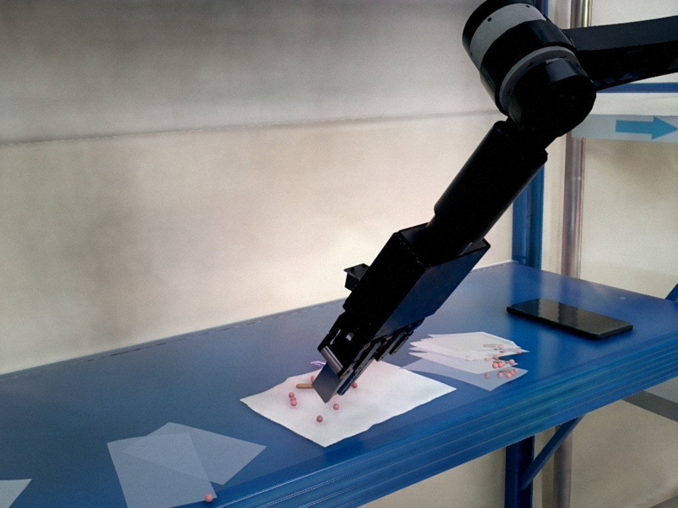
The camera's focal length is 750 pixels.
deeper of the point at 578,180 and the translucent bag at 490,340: the point at 578,180
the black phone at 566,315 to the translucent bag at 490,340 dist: 17.5 centimeters
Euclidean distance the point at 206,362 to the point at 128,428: 17.4 centimeters
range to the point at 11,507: 58.6 centimeters
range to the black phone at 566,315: 97.4 centimeters
